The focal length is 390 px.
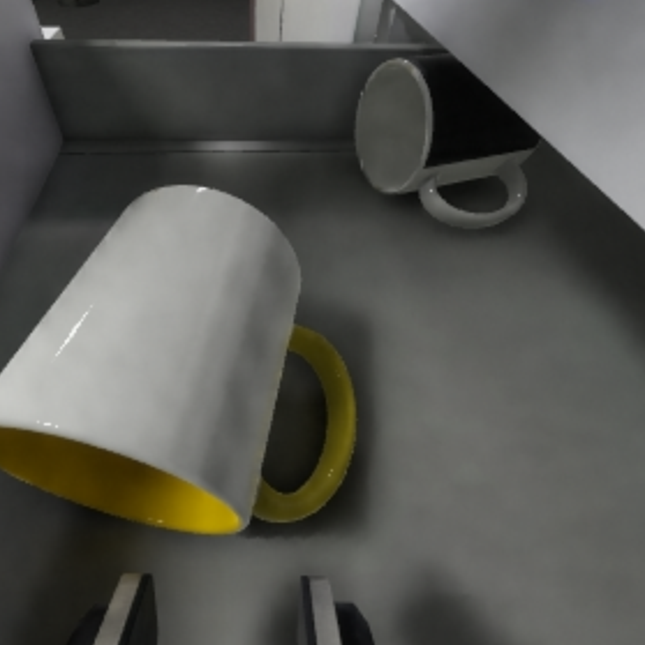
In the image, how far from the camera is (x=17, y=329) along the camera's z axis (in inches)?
6.71

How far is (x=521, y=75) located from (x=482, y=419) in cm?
14.7

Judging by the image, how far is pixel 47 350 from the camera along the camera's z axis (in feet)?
0.275

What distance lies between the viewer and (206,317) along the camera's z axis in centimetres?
10.1

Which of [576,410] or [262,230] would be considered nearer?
[262,230]

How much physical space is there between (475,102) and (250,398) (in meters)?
0.228

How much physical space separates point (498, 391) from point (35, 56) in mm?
356

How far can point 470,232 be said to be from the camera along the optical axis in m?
0.276

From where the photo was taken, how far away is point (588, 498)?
174 mm

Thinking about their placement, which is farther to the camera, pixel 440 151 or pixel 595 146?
pixel 440 151

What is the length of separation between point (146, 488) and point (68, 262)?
0.145 meters

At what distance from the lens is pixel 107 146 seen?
0.923 ft

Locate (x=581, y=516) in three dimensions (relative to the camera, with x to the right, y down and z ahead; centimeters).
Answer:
(9.4, 7.5, 16.8)

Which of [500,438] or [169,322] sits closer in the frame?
[169,322]

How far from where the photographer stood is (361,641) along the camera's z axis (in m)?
0.079

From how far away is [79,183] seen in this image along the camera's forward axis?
249 millimetres

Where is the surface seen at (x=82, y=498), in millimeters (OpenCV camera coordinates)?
(-88, 63, 125)
